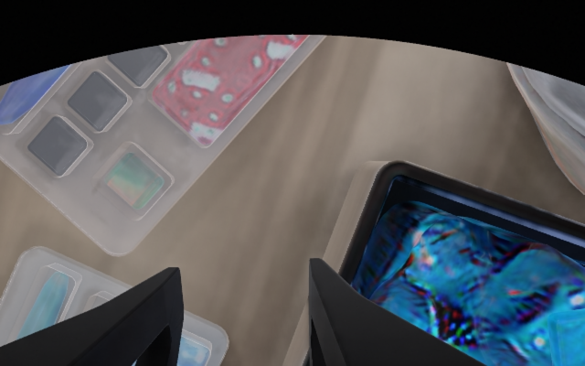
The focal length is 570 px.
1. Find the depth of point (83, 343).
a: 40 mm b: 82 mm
b
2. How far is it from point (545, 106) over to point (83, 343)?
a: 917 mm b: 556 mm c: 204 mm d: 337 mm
c
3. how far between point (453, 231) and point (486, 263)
18 mm
